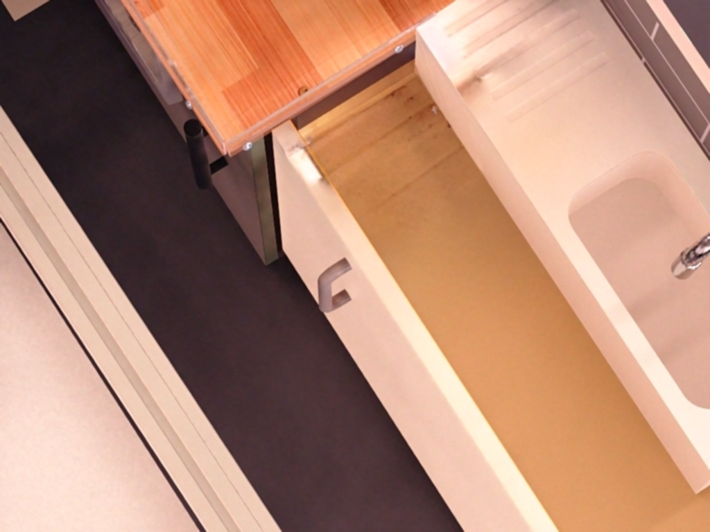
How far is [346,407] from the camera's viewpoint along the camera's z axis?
2381mm

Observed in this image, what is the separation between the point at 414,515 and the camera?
236.4cm

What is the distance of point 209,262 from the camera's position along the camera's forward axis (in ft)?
7.89

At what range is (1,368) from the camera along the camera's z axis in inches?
75.03

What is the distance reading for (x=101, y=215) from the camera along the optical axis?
241.2cm

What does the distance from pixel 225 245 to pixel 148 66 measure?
0.27 m

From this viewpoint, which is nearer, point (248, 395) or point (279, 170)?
point (279, 170)

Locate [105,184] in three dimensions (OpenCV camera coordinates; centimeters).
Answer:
(-20.9, -6.8, 241.7)

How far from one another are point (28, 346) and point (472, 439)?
302 millimetres

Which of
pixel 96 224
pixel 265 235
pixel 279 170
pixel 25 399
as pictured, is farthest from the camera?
pixel 96 224

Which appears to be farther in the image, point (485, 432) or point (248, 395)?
point (248, 395)

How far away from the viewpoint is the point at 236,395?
2.38m

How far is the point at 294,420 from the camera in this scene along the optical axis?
2.38m

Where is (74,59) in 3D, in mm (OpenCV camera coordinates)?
(-237, -174, 2438)

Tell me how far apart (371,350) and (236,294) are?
23.9 cm

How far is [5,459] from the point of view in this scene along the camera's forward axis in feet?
6.21

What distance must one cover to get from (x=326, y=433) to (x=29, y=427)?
0.52 metres

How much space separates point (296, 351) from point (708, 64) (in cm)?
42.6

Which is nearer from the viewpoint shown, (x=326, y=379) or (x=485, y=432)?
(x=485, y=432)

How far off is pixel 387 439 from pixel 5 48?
46.4 cm

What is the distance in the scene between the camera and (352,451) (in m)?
2.37

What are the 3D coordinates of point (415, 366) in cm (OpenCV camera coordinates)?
(4.2, 6.9, 198.7)

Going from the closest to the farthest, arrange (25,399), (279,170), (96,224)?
1. (25,399)
2. (279,170)
3. (96,224)
